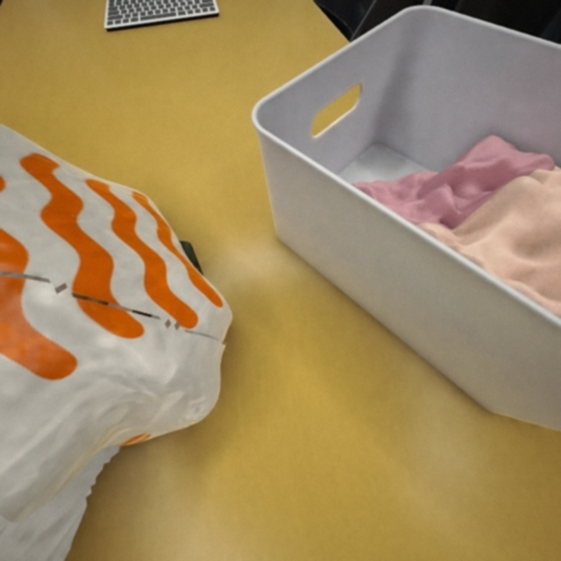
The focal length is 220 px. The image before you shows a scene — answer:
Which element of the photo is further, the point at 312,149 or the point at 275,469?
the point at 312,149

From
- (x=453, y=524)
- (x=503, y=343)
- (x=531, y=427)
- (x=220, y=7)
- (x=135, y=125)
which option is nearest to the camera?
(x=503, y=343)

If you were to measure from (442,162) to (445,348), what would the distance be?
30.6cm

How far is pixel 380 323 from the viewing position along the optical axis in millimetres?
277

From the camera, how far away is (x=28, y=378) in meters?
0.120

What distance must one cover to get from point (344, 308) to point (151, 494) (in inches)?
11.29

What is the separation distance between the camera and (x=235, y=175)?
0.380 m

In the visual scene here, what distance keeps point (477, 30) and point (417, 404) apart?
423 millimetres

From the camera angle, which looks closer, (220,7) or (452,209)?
(452,209)

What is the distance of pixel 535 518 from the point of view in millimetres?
204

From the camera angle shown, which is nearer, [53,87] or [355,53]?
[355,53]

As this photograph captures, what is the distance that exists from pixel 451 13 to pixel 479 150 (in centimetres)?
15.4

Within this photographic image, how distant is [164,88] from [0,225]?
54.1cm

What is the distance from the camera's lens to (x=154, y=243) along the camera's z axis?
0.728 feet

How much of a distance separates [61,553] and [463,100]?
1.971 feet

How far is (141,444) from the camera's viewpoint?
0.233 meters

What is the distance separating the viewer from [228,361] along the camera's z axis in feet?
0.865

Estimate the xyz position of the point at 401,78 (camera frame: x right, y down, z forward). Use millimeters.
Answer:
(174, -290, 310)

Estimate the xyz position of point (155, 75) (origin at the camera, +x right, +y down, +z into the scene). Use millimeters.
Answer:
(-294, -482, 508)

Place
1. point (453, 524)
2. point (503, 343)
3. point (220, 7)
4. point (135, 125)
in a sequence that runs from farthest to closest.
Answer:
point (220, 7), point (135, 125), point (453, 524), point (503, 343)

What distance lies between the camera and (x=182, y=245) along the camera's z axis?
0.281 metres

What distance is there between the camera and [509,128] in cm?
27.1

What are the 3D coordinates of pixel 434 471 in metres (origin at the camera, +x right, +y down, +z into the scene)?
(0.156, 0.194, 0.219)
